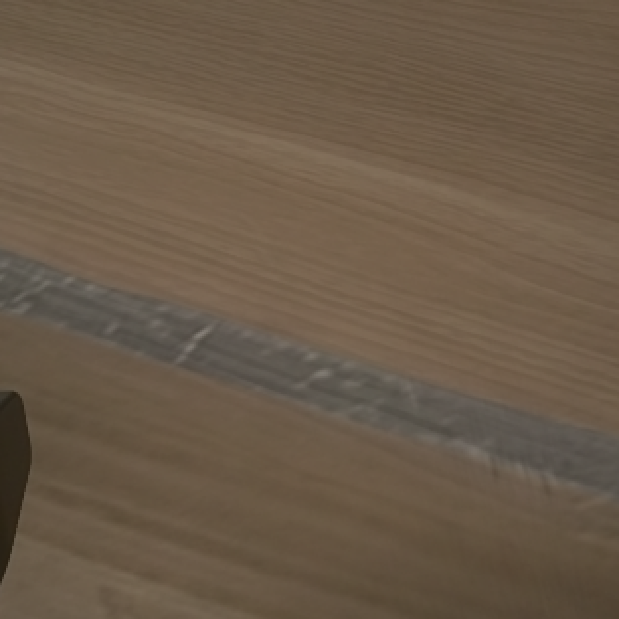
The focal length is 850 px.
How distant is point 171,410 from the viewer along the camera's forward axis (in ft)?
0.84

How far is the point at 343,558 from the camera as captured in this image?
22.9 centimetres

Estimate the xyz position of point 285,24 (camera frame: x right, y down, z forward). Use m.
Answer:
(-0.010, -0.121, 0.373)

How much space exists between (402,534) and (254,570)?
4.2cm

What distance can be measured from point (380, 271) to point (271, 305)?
39 mm

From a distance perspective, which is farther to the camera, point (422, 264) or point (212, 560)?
point (422, 264)

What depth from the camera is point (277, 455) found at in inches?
9.75

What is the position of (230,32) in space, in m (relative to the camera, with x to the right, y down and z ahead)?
(-0.034, -0.117, 0.369)

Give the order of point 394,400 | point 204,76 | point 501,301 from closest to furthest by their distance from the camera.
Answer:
1. point 394,400
2. point 501,301
3. point 204,76

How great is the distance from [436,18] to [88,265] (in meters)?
0.19

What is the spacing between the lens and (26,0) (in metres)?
0.38

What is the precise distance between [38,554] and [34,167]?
0.15 metres

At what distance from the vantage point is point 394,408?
25.8cm

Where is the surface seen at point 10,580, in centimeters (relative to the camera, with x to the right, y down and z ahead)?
(-8.0, 7.2, 22.4)

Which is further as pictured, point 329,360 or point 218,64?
point 218,64

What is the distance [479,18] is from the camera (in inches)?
14.83

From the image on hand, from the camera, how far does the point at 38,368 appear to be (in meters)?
0.27

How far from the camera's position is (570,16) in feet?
1.24

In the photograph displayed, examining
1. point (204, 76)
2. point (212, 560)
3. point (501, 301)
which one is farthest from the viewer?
point (204, 76)

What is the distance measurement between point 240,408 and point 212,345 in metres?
0.03

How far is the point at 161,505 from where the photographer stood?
0.780 ft

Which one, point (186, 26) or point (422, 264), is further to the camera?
point (186, 26)

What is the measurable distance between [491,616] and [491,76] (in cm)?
22.1
